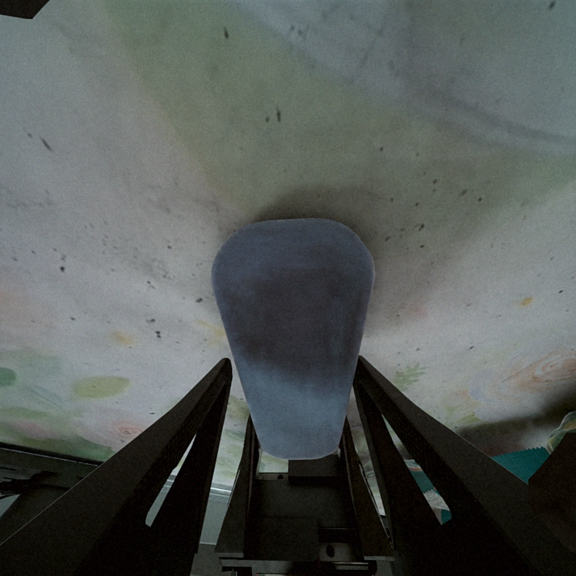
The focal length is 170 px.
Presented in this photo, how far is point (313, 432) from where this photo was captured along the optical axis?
9.6 cm

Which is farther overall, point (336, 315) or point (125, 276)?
point (125, 276)

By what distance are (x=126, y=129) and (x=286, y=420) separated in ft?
0.459

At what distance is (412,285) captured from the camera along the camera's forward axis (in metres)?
0.092

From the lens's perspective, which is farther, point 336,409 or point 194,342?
point 194,342

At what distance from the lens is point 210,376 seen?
78 millimetres

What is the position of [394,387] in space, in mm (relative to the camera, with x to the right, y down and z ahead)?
(42, 40, 69)

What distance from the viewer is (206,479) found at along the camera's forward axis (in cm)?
6.7

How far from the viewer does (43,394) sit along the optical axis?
0.463 ft

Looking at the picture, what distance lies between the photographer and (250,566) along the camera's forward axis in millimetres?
116

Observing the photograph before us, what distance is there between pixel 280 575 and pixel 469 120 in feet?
0.868

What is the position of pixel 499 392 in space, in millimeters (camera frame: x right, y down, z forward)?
(172, 85, 140)

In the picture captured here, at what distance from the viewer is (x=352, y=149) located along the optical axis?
0.210 ft

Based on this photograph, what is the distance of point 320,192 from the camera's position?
71mm

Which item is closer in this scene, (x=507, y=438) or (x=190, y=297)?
(x=190, y=297)

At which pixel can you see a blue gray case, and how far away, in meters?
(270,293), 0.053 meters

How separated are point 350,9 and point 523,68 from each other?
0.189 feet

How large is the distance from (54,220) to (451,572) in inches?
6.87
